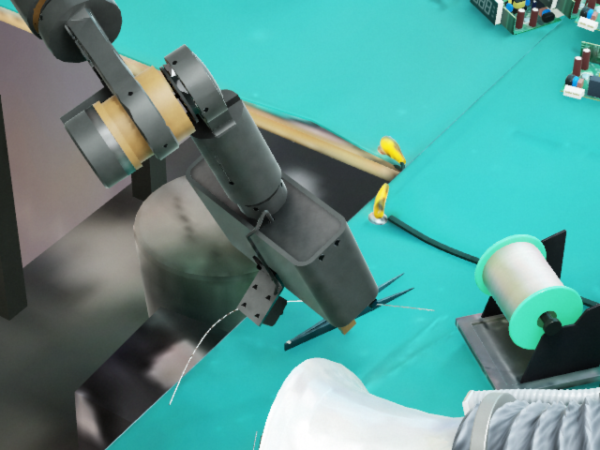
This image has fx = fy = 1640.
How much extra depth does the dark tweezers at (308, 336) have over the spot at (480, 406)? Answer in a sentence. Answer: The dark tweezers at (308, 336) are farther by 314 mm.
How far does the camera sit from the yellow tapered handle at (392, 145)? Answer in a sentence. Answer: That's 1490 mm.
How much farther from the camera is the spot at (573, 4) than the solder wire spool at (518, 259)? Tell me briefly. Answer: 414 mm more distance.
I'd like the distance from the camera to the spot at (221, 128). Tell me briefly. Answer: Roughly 1082 mm from the viewpoint.
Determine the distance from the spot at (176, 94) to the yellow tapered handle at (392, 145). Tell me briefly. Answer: Roughly 453 mm in a straight line.
